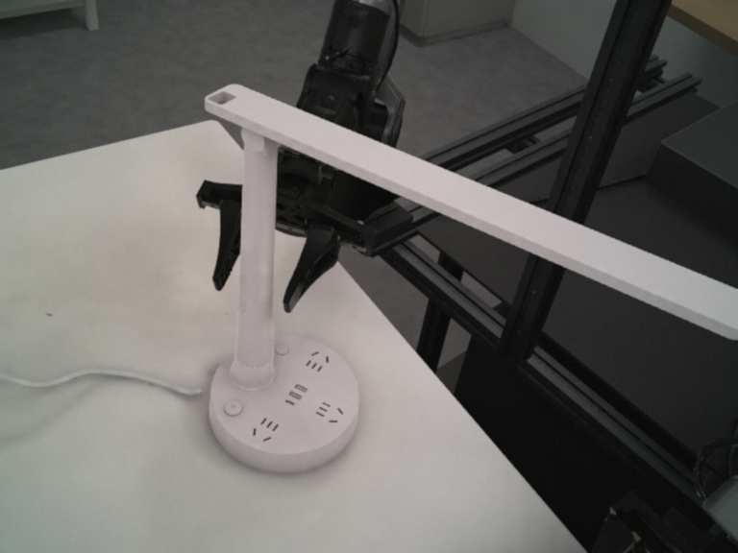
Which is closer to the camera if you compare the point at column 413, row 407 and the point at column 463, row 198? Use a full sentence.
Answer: From the camera's viewpoint, the closer of the point at column 413, row 407 and the point at column 463, row 198 is the point at column 463, row 198.
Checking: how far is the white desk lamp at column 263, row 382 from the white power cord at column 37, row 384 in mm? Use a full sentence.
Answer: As the crow flies, the white desk lamp at column 263, row 382 to the white power cord at column 37, row 384 is 203 millimetres.
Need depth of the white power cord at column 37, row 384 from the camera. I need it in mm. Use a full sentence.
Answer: The estimated depth of the white power cord at column 37, row 384 from the camera is 731 millimetres.
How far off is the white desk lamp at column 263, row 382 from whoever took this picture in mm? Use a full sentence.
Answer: The camera is separated from the white desk lamp at column 263, row 382 by 761 millimetres.
